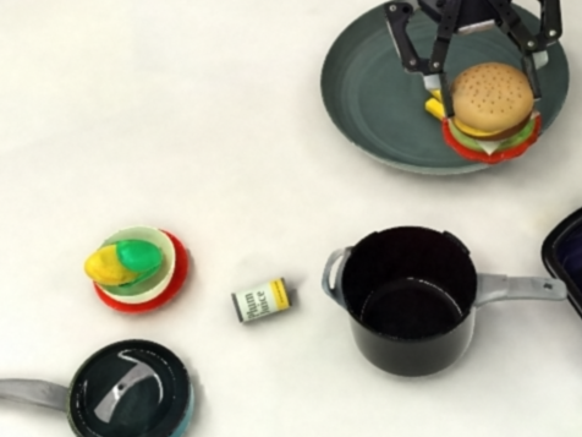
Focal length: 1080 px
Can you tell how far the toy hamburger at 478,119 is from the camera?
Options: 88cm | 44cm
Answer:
88cm
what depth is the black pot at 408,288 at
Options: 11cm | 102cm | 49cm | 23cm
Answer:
102cm
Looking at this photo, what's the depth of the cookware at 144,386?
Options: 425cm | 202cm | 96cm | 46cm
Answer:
96cm
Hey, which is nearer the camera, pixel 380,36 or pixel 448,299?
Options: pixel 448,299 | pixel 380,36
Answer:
pixel 448,299
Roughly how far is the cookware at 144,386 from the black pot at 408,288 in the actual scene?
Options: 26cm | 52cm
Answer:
26cm
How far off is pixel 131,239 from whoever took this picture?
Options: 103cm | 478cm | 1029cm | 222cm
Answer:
103cm
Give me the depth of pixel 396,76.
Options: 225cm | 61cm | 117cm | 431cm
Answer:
117cm
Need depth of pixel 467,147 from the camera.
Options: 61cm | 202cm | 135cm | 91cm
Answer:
91cm
